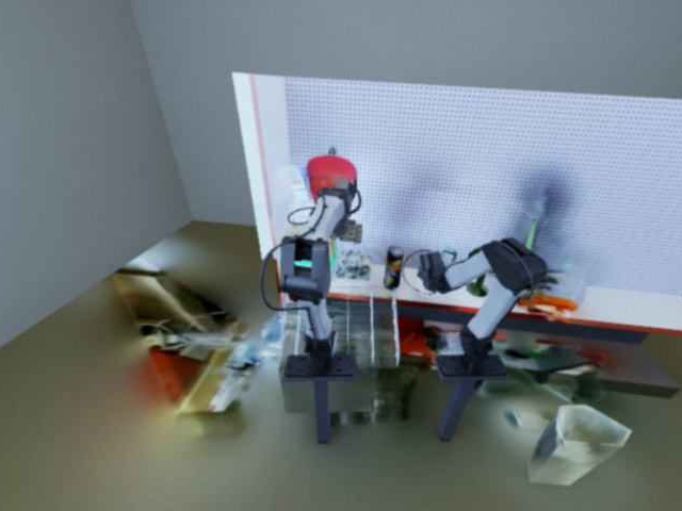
> Depth check: which is nearer the camera, the spot at (325, 286) or the spot at (321, 197)?
1) the spot at (325, 286) 2) the spot at (321, 197)
1
> I'm trying to figure out how much farther back the spot at (537, 455) is than the spot at (503, 312). Any idea?
1) 31.6 cm 2) 21.8 cm
2
> If you stretched a string from the off-white bin at (559, 444) straight to the spot at (565, 292), how long would it be?
1) 119.1 cm 2) 61.9 cm
2
> Depth estimate for the dark cylinder at (393, 258), please.
1) 262.0 cm 2) 406.7 cm 3) 168.8 cm 4) 108.8 cm
4
> Find the depth of the off-white bin at (559, 444).
1) 51.5 cm 2) 112.0 cm 3) 75.9 cm 4) 34.9 cm
3
> In this picture, how far from the camera is the spot at (286, 375)?
1) 80.8 cm 2) 624.6 cm 3) 316.0 cm 4) 159.8 cm
1
> If I'm looking through this camera, how far away is the spot at (483, 351)?
1) 45.3 cm 2) 78.0 cm
2
